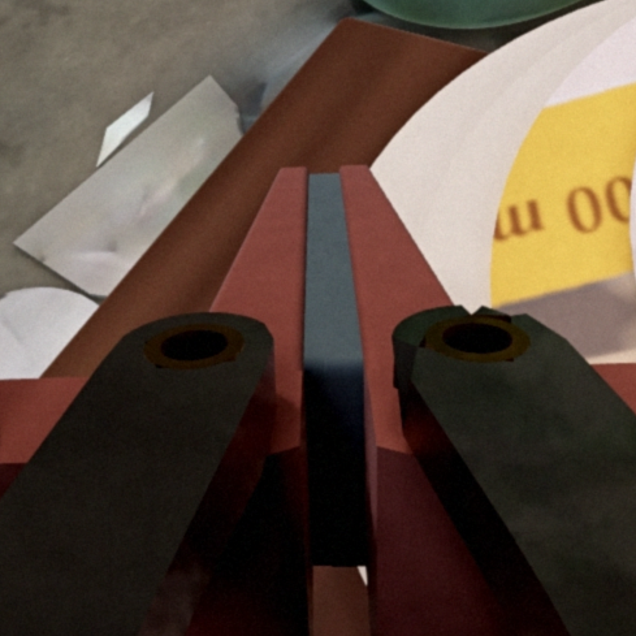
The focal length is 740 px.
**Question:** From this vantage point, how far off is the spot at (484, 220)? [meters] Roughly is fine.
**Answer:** 0.17 meters

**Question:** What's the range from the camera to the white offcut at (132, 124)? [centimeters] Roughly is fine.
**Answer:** 67 centimeters

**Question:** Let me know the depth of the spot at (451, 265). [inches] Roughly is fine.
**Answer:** 6 inches

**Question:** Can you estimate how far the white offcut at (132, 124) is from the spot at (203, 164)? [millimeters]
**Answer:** 102 millimeters

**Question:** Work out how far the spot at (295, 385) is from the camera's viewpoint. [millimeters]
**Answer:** 49 millimeters

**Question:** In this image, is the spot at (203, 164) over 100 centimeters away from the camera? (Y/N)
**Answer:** N

